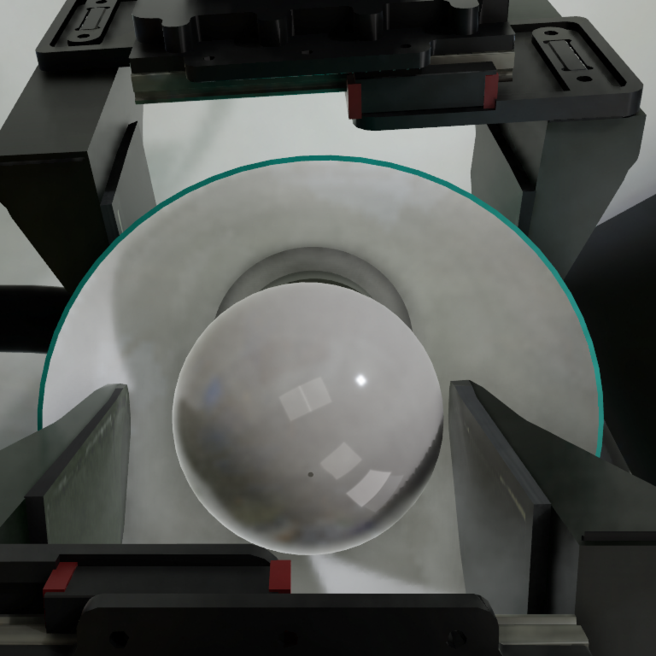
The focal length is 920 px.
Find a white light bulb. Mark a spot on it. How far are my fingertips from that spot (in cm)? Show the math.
Where the fingertips would meet: at (293, 438), depth ≈ 20.5 cm
White light bulb: at (262, 432), depth ≈ 16.9 cm
Forward = object depth − fingertip depth = 16.9 − 20.5 = -3.6 cm
Right of the fingertips ≈ -0.5 cm
Down from the fingertips ≈ -0.5 cm
Distance = √(forward² + right² + down²) = √((-3.6)² + (-0.5)² + (-0.5)²) = 3.7 cm
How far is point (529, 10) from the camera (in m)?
0.25
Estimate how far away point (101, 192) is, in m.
0.21
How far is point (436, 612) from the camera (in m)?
0.11
